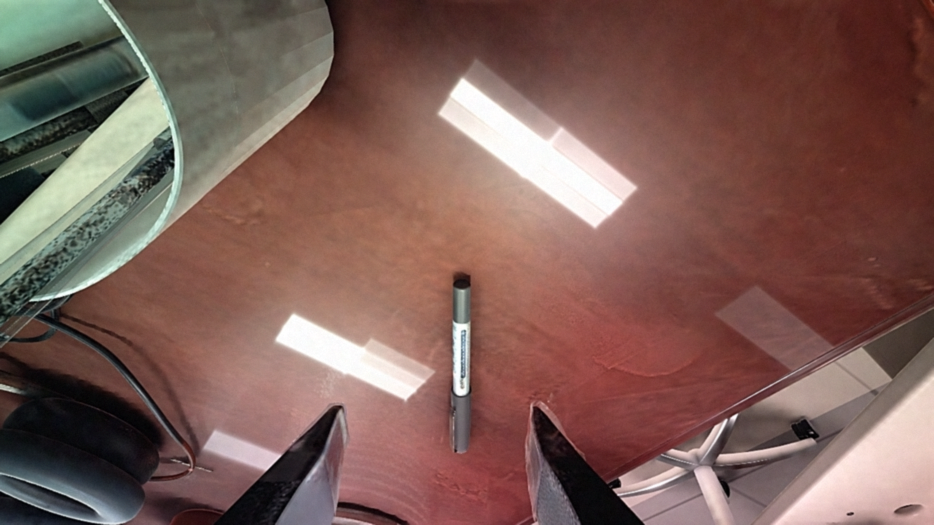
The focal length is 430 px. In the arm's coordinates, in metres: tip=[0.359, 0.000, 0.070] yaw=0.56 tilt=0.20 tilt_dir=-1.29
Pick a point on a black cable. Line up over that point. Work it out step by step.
Black cable: pixel (149, 400)
Going straight down, the gripper lands at: (460, 213)
Error right in the picture ≈ -0.177 m
Error up in the picture ≈ -0.119 m
Picture right, in the arm's axes = (cos(yaw), sin(yaw)) = (cos(0.56), sin(0.56)) = (0.847, 0.531)
Picture up, in the arm's axes = (-sin(yaw), cos(yaw)) = (-0.531, 0.847)
Move = error right * picture right + error up * picture up = -0.177 * (0.847, 0.531) + (-0.119) * (-0.531, 0.847) = (-0.087, -0.195) m
New position = tip + move = (0.359, 0.000) + (-0.087, -0.195) = (0.272, -0.195) m
Distance to move = sqrt((-0.087)^2 + (-0.195)^2) = 0.214 m
Lined up already (within 0.02 m)? 0.214 >= 0.02, so no
